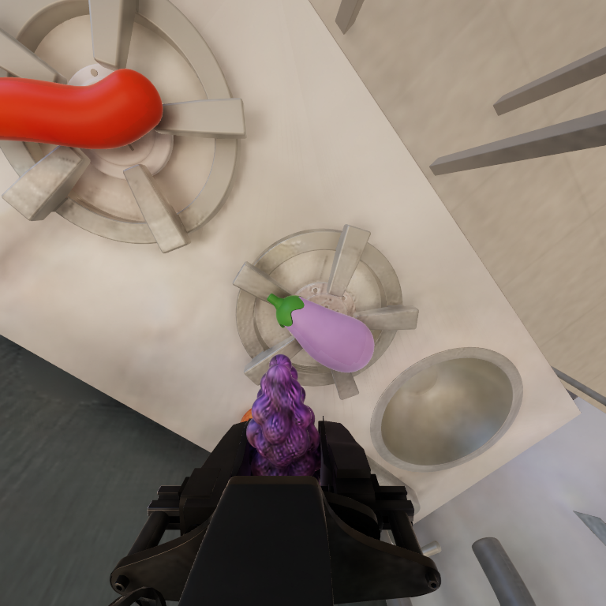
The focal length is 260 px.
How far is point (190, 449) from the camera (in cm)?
30.1
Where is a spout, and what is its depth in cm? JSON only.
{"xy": [514, 596], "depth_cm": 15.5}
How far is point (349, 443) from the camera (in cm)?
11.5
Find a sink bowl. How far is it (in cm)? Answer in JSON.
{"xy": [433, 401], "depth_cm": 32.6}
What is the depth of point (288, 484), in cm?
7.2
